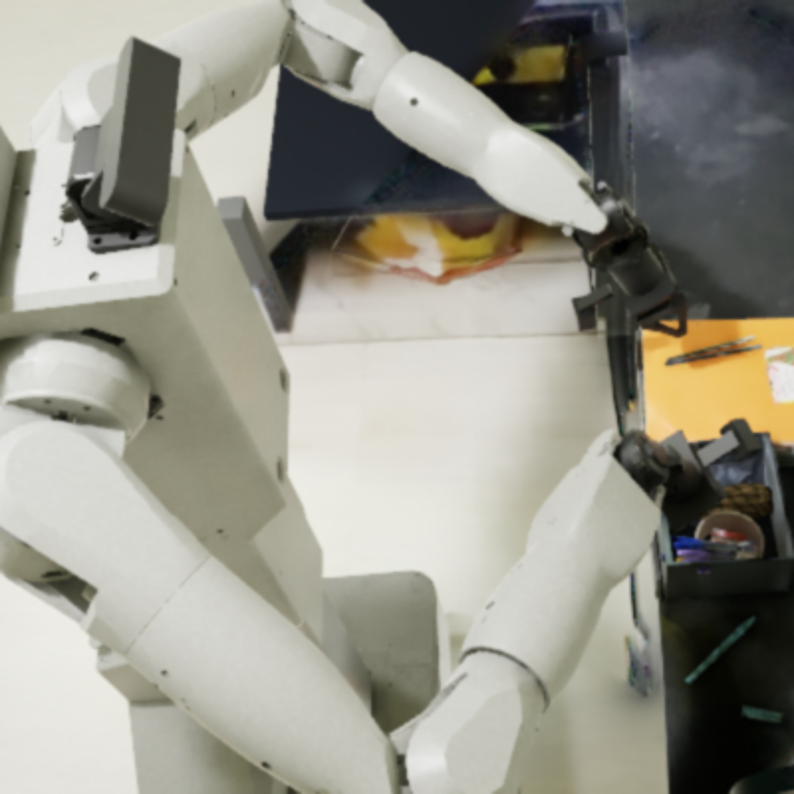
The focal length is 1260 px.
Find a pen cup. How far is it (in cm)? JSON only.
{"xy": [747, 527], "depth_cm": 163.3}
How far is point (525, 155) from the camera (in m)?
1.528
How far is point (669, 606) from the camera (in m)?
1.630
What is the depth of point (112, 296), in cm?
105.3
